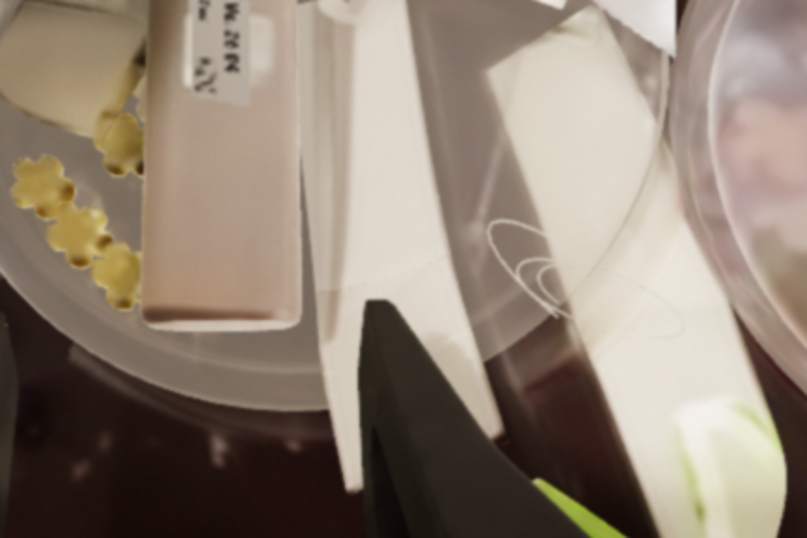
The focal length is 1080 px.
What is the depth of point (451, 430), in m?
0.10
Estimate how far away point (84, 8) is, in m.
0.18
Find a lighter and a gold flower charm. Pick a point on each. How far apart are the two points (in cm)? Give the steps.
Lighter: at (204, 34), depth ≈ 16.2 cm
Gold flower charm: at (71, 233), depth ≈ 16.8 cm
Gap in the image plane ≈ 3.7 cm
Depth gap = 16.8 − 16.2 = 0.6 cm
Distance = √(gap in the image plane² + depth gap²) = √(3.7² + 0.6²) = 3.7 cm
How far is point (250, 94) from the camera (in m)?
0.16
